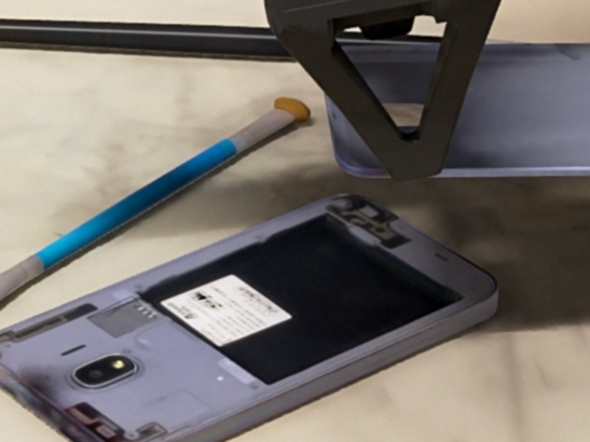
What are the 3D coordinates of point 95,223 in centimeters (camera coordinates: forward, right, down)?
(105.0, -6.4, 0.1)

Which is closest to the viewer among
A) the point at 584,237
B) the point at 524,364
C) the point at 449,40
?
the point at 449,40

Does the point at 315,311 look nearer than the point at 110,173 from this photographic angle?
Yes

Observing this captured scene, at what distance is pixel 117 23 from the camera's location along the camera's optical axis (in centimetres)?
116.1

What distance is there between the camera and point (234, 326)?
100.7cm

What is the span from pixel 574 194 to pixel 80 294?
176 millimetres

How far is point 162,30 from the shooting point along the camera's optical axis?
115.8cm

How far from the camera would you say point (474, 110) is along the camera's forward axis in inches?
39.36

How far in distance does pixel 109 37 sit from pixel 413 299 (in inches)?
7.58

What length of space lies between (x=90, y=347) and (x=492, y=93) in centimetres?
14.8

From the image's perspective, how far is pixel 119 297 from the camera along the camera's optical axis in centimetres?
101.0

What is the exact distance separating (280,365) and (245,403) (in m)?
0.03

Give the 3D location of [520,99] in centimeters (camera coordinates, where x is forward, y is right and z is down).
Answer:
(100.6, 7.0, -3.8)

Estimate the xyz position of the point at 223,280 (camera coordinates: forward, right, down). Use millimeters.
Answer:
(1029, -23, 19)

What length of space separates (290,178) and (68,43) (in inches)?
4.54

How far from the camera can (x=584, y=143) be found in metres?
0.98

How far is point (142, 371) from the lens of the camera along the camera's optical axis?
975mm

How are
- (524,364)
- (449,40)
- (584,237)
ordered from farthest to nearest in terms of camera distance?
(584,237), (524,364), (449,40)

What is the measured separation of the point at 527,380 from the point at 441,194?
11.2 centimetres

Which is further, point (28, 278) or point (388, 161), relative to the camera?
point (28, 278)

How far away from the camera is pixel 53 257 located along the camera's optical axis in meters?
1.03

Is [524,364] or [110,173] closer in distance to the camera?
[524,364]

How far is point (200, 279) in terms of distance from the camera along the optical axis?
1029mm
